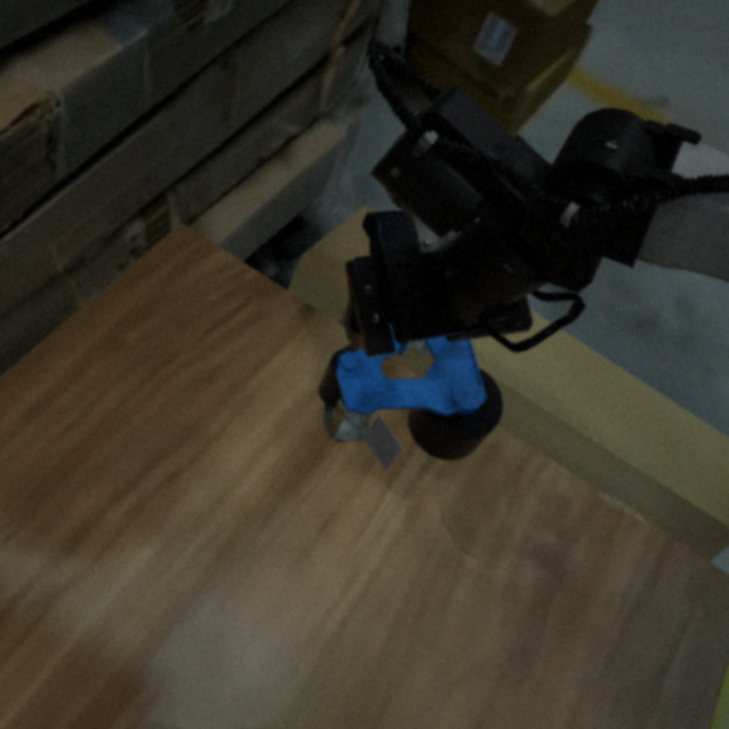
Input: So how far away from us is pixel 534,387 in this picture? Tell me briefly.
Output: Measured from the camera, pixel 534,387 is 104.0 cm away.
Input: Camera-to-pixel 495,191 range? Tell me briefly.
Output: The range from the camera to pixel 495,191 is 63.0 cm.
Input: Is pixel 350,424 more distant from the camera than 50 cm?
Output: Yep.
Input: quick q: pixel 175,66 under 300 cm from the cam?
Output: Yep.
